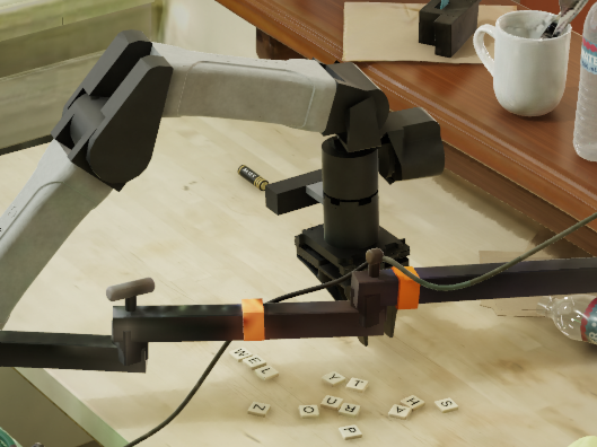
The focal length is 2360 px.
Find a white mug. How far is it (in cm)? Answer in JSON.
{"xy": [529, 63], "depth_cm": 258.1}
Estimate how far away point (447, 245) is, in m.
2.698
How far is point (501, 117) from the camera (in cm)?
263.0
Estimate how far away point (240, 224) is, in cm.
272.3
